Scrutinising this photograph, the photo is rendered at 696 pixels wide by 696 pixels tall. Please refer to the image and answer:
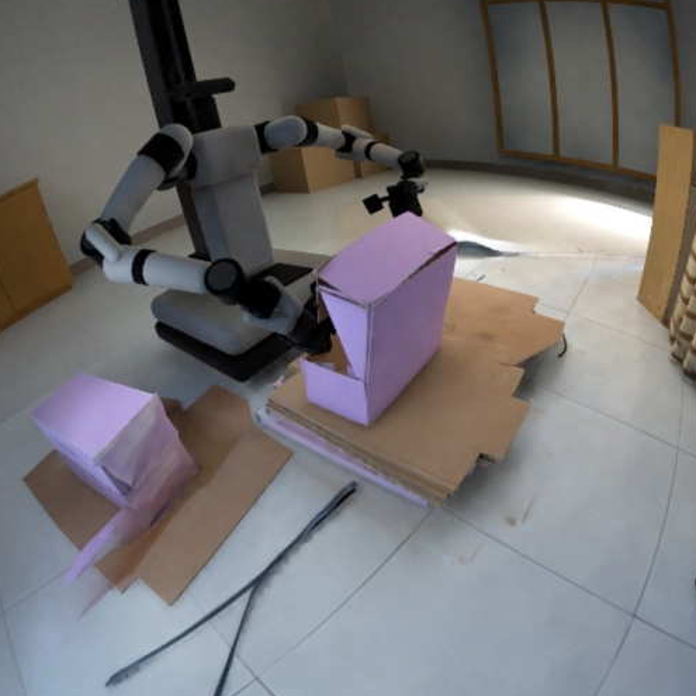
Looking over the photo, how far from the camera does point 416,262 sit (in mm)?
598

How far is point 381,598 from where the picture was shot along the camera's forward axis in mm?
474

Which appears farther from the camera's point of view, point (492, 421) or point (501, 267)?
point (501, 267)

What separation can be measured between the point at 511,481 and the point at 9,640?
1.020 metres

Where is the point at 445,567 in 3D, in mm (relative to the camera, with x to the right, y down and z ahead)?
(158, 332, 503)

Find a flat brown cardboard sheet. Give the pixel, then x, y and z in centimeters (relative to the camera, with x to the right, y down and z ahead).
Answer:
(234, 436), at (-24.9, 19.4, 79.0)

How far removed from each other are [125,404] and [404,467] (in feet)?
1.633

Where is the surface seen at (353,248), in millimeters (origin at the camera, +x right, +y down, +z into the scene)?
(11, -158, 588)

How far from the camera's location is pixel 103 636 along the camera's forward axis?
0.402 meters

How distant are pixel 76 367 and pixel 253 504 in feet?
3.331

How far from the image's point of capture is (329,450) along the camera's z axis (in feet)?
2.311

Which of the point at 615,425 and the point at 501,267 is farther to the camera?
the point at 501,267

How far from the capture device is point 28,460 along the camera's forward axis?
2.512 ft

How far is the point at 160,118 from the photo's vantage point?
0.830 meters

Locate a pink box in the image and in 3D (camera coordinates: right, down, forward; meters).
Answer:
(124,430), at (-0.369, 0.135, 0.540)

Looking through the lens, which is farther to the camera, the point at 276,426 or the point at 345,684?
the point at 276,426

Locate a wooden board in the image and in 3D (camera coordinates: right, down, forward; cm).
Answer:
(664, 234), at (101.4, -37.6, 88.2)

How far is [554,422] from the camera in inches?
28.20

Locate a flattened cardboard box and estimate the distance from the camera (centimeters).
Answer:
[460,402], 68.7 centimeters

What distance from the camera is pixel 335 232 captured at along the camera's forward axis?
1.975m
